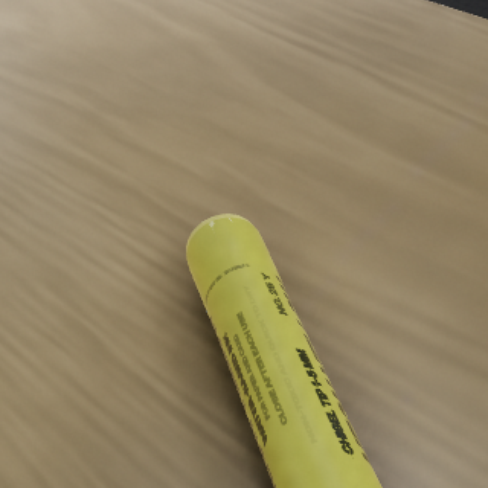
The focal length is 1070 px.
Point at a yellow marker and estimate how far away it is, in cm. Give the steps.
Location: (260, 322)
Opposite edges: (242, 403), (322, 367)
Span in pixels = √((322 - 242)² + (403 - 367)²) = 88 px
Actual span ≈ 1.7 cm
Distance = focal length × actual span / span in pixels = 1070 × 1.7 / 88 = 20.7 cm
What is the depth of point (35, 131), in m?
0.33
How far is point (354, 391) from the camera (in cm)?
21.6
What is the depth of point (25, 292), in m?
0.26
